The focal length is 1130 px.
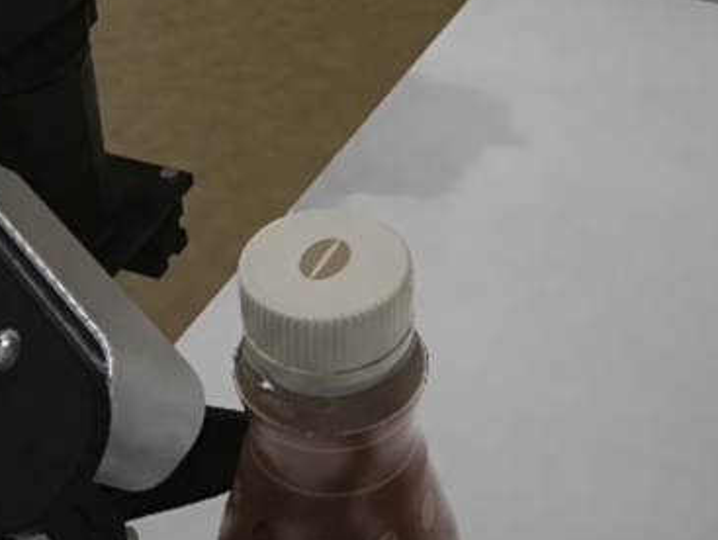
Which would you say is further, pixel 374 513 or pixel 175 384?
pixel 374 513

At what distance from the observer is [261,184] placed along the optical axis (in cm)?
175.0

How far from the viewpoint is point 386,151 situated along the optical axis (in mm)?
511

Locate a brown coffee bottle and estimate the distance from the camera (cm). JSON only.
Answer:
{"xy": [359, 503], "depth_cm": 21.9}

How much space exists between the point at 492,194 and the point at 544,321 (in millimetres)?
80

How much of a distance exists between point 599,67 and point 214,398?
27.7 cm

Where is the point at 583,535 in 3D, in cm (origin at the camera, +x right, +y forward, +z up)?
(6.9, 35.3, -8.2)

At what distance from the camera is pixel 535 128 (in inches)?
20.57

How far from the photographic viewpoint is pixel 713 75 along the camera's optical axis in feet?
1.82

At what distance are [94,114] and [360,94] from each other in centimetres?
148.3

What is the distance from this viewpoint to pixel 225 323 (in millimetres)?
427

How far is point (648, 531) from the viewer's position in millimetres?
354

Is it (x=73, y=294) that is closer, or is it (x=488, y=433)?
(x=73, y=294)

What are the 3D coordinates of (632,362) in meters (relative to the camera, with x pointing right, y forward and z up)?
(0.098, 0.409, -0.033)

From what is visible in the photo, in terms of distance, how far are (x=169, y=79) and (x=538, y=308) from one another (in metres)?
1.65

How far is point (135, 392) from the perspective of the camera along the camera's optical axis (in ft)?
0.48

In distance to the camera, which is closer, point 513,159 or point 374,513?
point 374,513

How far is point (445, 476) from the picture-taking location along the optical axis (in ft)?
1.22
